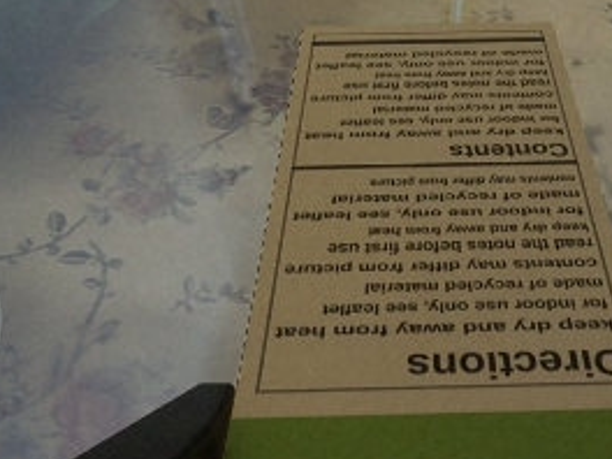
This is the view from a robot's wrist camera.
Question: Measured from the camera, is the small carton at (376, 395) farther than point (286, 151)? True or false?
Answer: false

Question: How much distance lies between point (286, 151) and the small carton at (376, 395), point to point, in centimeters?
Answer: 5.0 centimeters

Question: Which is farther out, point (555, 216) or point (471, 383)?
Answer: point (555, 216)

Question: Could you tell me how far apart point (471, 383) and point (453, 105) really are, in centimeters?
Answer: 6.0 centimeters

